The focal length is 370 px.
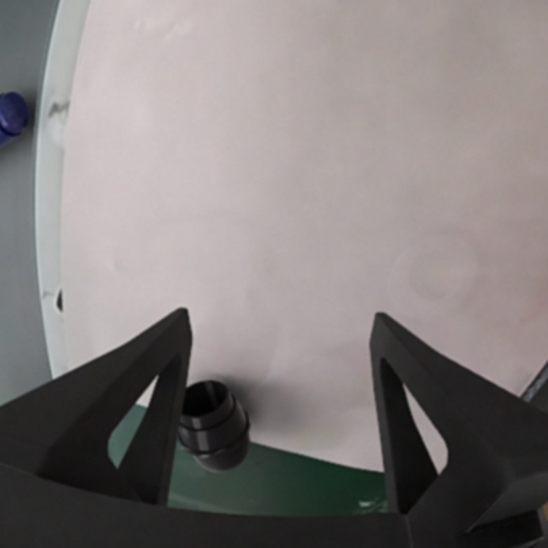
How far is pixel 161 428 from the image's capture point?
95 mm

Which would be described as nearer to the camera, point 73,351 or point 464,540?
point 464,540

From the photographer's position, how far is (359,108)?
0.156 metres

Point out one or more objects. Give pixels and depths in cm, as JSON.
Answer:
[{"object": "blue microphone", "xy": [3, 122], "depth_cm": 16.4}]

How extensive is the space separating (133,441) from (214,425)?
0.418 feet

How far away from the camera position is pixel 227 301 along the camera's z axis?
0.704 feet

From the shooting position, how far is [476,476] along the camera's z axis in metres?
0.048

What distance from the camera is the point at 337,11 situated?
136 mm

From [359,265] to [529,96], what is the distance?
0.427 ft

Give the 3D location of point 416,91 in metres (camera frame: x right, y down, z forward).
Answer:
(0.066, -0.086, 0.148)

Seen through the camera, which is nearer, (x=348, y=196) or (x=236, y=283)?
(x=348, y=196)

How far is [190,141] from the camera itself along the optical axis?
17.4cm

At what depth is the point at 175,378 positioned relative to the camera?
0.343 ft

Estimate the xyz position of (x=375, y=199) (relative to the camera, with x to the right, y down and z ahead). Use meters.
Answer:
(0.050, -0.037, 0.175)

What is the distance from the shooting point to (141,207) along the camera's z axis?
0.195m

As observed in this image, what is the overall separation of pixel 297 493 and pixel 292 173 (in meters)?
0.296

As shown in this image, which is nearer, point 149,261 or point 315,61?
point 315,61

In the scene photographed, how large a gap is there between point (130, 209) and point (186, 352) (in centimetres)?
11.6
